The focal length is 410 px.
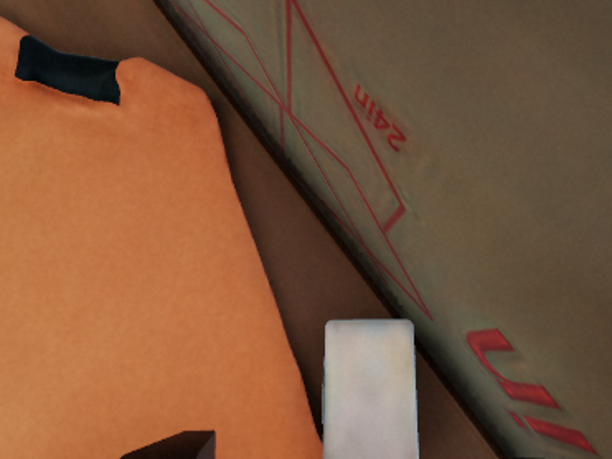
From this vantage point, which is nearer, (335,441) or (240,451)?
(335,441)

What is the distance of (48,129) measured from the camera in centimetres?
16.0

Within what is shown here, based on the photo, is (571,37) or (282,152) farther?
(282,152)

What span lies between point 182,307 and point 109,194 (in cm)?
4.8

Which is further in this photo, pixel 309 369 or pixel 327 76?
pixel 309 369

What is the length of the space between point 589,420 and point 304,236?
9.4 cm

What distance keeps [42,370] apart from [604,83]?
156 millimetres

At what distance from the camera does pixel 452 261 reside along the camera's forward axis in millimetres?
84

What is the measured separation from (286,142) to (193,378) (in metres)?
0.08

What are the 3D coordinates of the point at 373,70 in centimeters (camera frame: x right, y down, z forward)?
(1.2, -2.7, 7.0)

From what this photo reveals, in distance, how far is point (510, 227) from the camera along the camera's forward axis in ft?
0.20

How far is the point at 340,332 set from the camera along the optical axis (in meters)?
0.10

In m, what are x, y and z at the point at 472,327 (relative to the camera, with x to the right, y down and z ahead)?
(0.041, 0.024, 0.094)

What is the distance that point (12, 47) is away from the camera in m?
0.16

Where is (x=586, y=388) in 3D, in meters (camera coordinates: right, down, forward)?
(0.049, 0.028, 0.066)

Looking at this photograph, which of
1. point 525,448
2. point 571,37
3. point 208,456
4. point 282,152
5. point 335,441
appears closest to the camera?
point 571,37

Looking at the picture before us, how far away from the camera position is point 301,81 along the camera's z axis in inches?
4.03

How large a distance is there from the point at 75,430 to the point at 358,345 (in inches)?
3.59

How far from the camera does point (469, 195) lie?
65 millimetres

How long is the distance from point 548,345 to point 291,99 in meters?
0.09

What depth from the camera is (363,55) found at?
0.07m

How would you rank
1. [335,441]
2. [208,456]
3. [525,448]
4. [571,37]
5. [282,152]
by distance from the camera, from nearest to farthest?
[571,37] → [208,456] → [335,441] → [525,448] → [282,152]

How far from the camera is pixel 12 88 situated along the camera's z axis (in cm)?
16.5
